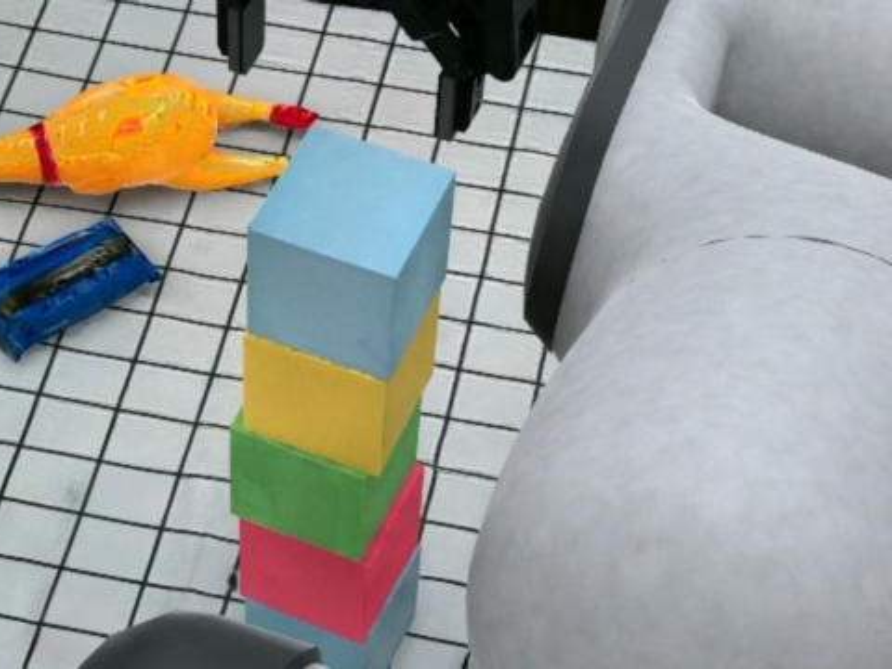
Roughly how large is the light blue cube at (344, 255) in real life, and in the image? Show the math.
Actual span ~ 9.9 cm
Endpoints: (310, 354), (383, 147)
Apparent span = sqrt((383 - 310)**2 + (354 - 147)**2) = 219 px
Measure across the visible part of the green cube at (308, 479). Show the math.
Actual span ~ 8.9 cm
Endpoints: (230, 479), (404, 479)
Apparent span = 404 - 230 = 174 px
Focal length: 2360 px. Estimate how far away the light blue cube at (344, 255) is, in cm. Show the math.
Distance from the camera = focal length * actual span / apparent span = 2360 * 9.9 / 219 = 106.7 cm
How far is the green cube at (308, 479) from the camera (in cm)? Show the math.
Distance from the camera = focal length * actual span / apparent span = 2360 * 8.9 / 174 = 120.7 cm
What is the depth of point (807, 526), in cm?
43.3
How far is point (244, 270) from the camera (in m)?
1.466
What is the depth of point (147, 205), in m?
1.501
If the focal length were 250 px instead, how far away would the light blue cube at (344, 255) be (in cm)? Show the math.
Distance from the camera = focal length * actual span / apparent span = 250 * 9.9 / 219 = 11.3 cm
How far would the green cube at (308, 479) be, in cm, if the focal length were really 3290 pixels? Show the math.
Distance from the camera = focal length * actual span / apparent span = 3290 * 8.9 / 174 = 168.3 cm
